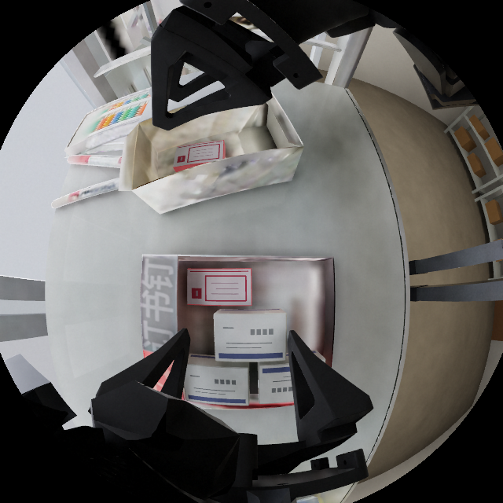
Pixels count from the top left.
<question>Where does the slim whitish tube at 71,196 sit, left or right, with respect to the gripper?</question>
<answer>left</answer>
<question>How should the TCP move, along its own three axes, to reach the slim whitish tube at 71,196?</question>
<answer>left by 23.9 cm, up by 10.7 cm and forward by 9.6 cm</answer>
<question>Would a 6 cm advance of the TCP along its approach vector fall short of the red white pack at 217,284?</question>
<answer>no</answer>
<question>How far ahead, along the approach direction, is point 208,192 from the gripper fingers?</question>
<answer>8.2 cm</answer>
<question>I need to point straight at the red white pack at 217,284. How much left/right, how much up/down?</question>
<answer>left by 1.7 cm and up by 2.2 cm</answer>
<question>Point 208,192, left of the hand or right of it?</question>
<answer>left</answer>
